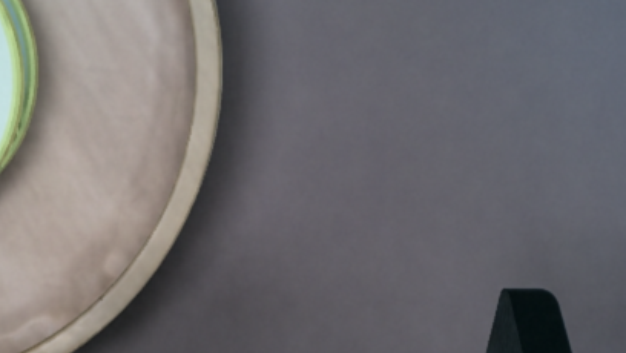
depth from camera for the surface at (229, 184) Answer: About 204 mm
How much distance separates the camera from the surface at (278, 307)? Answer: About 208 mm
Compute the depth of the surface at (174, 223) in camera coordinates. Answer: About 187 mm
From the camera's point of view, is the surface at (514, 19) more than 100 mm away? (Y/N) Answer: Y
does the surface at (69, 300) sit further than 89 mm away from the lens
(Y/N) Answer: Y
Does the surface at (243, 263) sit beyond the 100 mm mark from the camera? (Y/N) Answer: Y
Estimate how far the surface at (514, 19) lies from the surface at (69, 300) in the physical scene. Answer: About 103 mm
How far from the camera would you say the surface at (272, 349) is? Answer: About 209 mm
